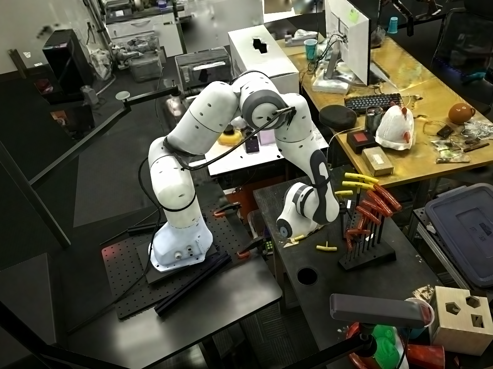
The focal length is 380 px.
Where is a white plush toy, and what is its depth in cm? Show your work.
Location: (401, 124)
Opposite edges: (391, 148), (400, 106)
Apparent span = sqrt((400 - 391)^2 + (148 - 106)^2) = 43 px
True span ≈ 19.9 cm
Depth = focal length * true span / apparent span = 380 * 19.9 / 43 = 175.9 cm
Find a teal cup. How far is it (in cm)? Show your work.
Location: (311, 52)
Opposite edges: (310, 39), (310, 60)
Apparent span = 60 - 39 = 21 px
True span ≈ 14.1 cm
Depth = focal length * true span / apparent span = 380 * 14.1 / 21 = 255.1 cm
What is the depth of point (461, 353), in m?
1.16
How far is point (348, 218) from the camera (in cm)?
156.7
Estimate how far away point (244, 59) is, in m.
2.10
